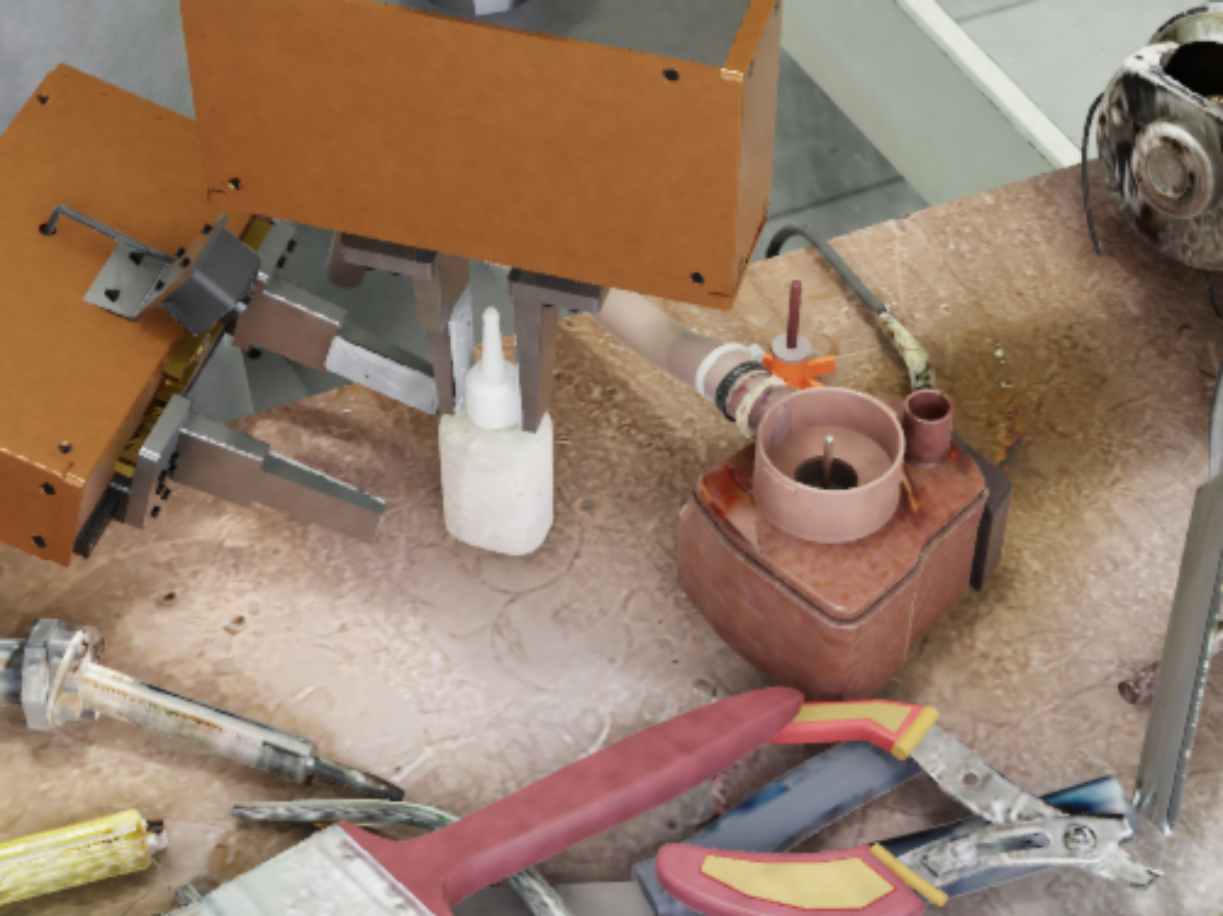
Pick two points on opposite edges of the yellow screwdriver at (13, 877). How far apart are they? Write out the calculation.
Real size ≈ 1.7 cm
Endpoints: (4, 842), (19, 899)
Size in the image = √((19 − 4)² + (899 − 842)²) = 59 px
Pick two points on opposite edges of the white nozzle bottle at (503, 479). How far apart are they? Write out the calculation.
Real size ≈ 3.5 cm
Endpoints: (441, 479), (553, 479)
Size in the image = 553 − 441 = 112 px
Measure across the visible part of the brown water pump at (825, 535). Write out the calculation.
Real size ≈ 10.2 cm
Endpoints: (721, 640), (952, 409)
Size in the image = √((952 − 721)² + (640 − 409)²) = 327 px
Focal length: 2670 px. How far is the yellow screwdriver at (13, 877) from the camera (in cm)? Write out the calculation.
Depth = focal length × real size / size in the image = 2670 × 1.7 / 59 = 76.9 cm
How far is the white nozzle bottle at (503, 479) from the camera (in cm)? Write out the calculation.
Depth = focal length × real size / size in the image = 2670 × 3.5 / 112 = 83.4 cm
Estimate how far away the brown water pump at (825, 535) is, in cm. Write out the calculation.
Depth = focal length × real size / size in the image = 2670 × 10.2 / 327 = 83.3 cm
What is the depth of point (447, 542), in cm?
85.9
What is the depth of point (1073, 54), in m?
2.077
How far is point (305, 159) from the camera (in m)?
0.740
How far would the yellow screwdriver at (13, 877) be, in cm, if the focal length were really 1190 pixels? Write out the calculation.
Depth = focal length × real size / size in the image = 1190 × 1.7 / 59 = 34.3 cm
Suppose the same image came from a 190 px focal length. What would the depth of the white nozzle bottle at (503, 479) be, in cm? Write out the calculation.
Depth = focal length × real size / size in the image = 190 × 3.5 / 112 = 5.9 cm
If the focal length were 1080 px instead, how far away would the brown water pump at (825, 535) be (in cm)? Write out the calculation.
Depth = focal length × real size / size in the image = 1080 × 10.2 / 327 = 33.7 cm
